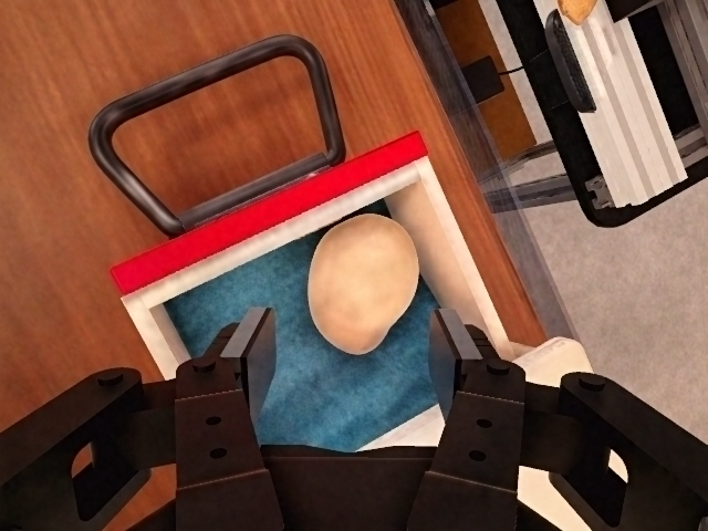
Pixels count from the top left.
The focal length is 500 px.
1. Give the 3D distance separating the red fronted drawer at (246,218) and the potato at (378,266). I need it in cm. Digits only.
5.0
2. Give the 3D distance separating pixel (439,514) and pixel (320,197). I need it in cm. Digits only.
12.1
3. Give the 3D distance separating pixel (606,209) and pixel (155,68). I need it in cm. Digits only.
28.0
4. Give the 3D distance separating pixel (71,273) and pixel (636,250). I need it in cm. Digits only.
115.1
